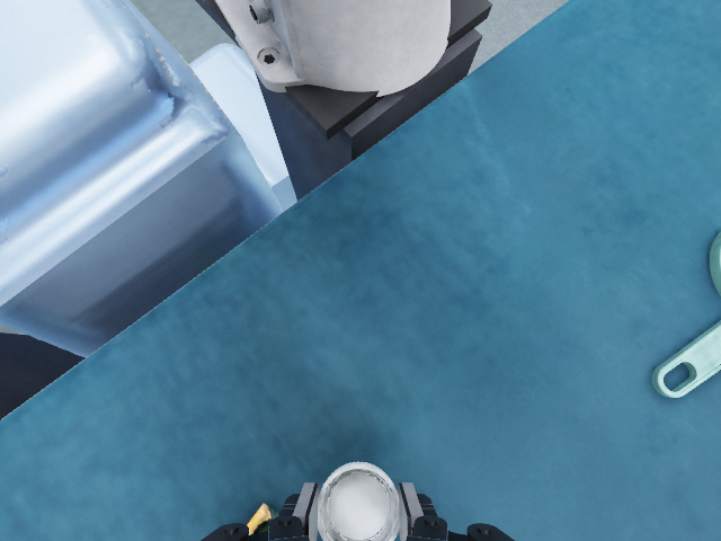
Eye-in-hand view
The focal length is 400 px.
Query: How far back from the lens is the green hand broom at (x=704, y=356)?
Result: Roughly 25.9 centimeters.
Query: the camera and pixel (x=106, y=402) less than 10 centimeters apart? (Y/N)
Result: N.
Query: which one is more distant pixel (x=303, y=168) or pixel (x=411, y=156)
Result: Pixel (x=303, y=168).
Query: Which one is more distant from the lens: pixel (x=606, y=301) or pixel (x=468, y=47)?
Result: Pixel (x=468, y=47).
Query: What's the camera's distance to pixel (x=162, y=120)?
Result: Roughly 33.5 centimeters.
